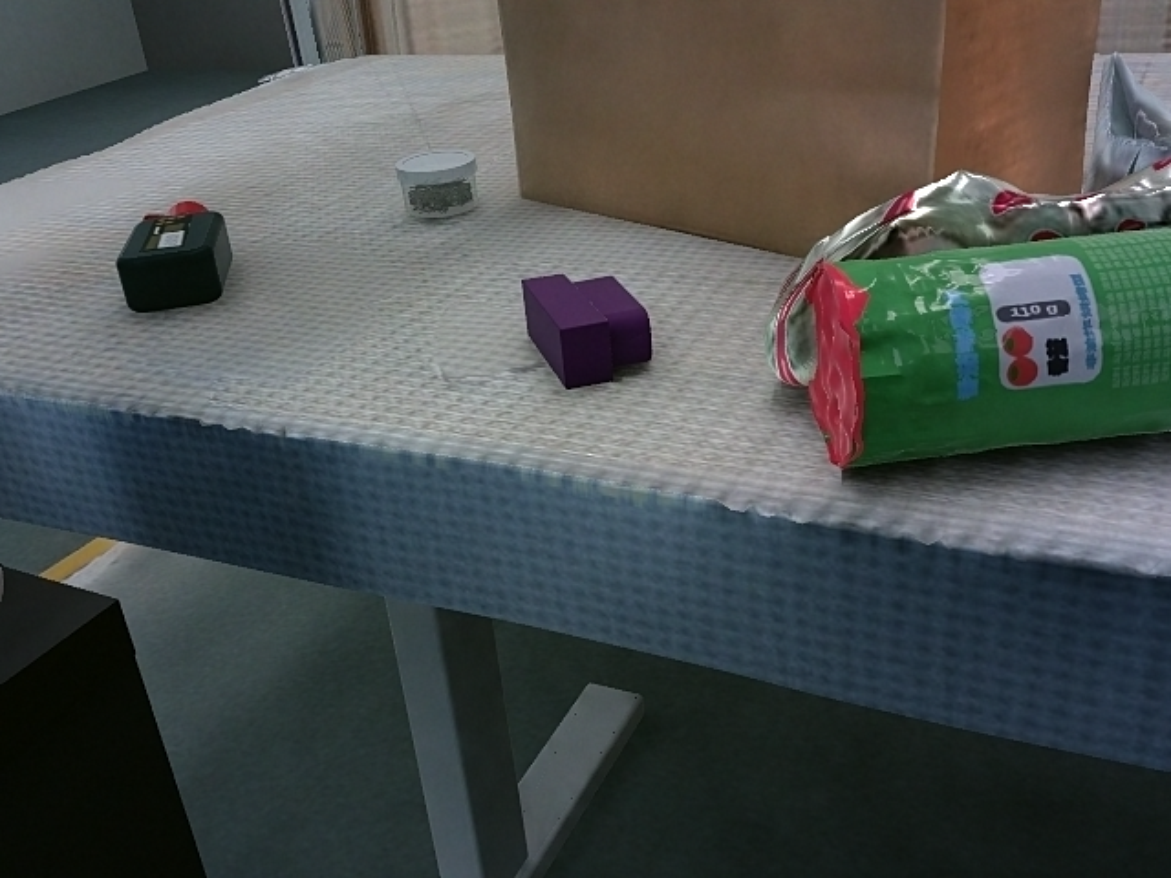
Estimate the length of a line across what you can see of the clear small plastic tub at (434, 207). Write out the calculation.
Real size ≈ 4.3 cm
Edges: (404, 202), (477, 193)
Size in the image = √((477 - 404)² + (202 - 193)²) = 74 px
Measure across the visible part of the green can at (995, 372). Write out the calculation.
Real size ≈ 6.5 cm
Edges: (982, 246), (1003, 446)
Size in the image = √((1003 - 982)² + (446 - 246)²) = 201 px
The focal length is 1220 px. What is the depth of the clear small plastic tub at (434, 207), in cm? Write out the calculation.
Distance = focal length · real size / size in the image = 1220 · 4.3 / 74 = 70.9 cm
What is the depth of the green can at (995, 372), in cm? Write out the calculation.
Distance = focal length · real size / size in the image = 1220 · 6.5 / 201 = 39.5 cm
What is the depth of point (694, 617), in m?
0.43
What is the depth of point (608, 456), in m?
0.44
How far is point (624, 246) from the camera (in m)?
0.64
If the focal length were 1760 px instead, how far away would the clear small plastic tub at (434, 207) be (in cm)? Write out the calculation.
Distance = focal length · real size / size in the image = 1760 · 4.3 / 74 = 102.3 cm
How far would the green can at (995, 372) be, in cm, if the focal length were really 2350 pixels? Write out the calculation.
Distance = focal length · real size / size in the image = 2350 · 6.5 / 201 = 76.0 cm
